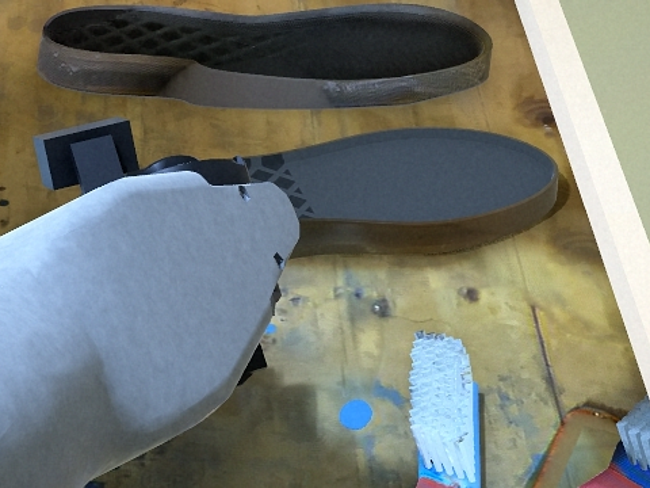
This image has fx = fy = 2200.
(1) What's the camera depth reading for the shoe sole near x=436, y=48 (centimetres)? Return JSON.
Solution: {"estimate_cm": 137}
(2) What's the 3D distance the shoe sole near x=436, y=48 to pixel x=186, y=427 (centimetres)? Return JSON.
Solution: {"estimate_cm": 64}
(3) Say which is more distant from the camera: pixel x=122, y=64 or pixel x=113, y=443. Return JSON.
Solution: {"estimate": "pixel x=122, y=64"}
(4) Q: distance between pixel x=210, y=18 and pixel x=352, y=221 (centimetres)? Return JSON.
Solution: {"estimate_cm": 24}
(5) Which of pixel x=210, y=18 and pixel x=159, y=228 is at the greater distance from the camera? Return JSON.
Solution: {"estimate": "pixel x=210, y=18"}
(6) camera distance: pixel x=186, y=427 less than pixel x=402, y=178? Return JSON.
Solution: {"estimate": true}
